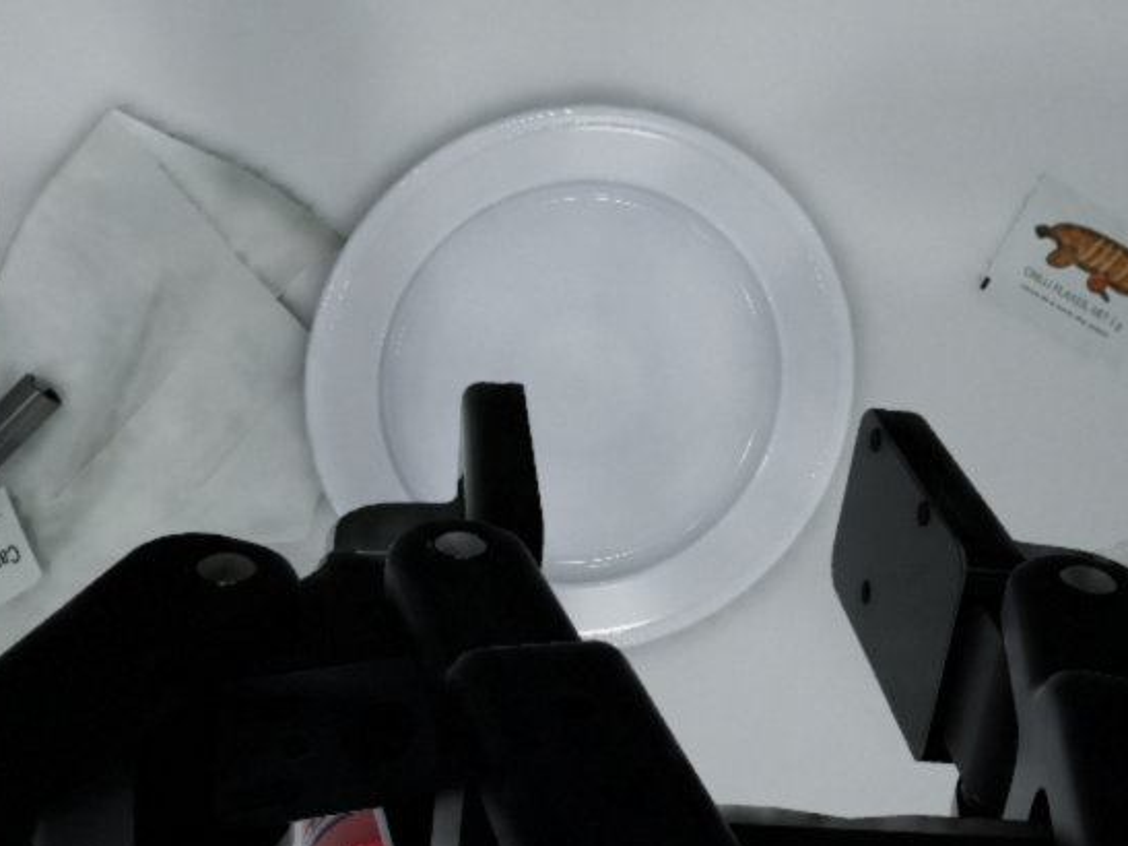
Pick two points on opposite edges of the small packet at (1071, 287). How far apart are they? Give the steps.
Physical span: about 4.6 cm
Opposite edges: (1047, 328), (1114, 214)
Span in pixels = sqrt((1114 - 1047)^2 + (328 - 214)^2) = 132 px
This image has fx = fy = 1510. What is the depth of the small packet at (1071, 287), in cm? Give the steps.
Depth = focal length * physical span / span in pixels = 1510 * 4.6 / 132 = 52.6 cm
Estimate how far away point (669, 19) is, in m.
0.502
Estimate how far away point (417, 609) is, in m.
0.113
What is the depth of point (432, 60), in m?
0.496
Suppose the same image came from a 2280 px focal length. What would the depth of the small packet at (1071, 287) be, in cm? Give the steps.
Depth = focal length * physical span / span in pixels = 2280 * 4.6 / 132 = 79.5 cm
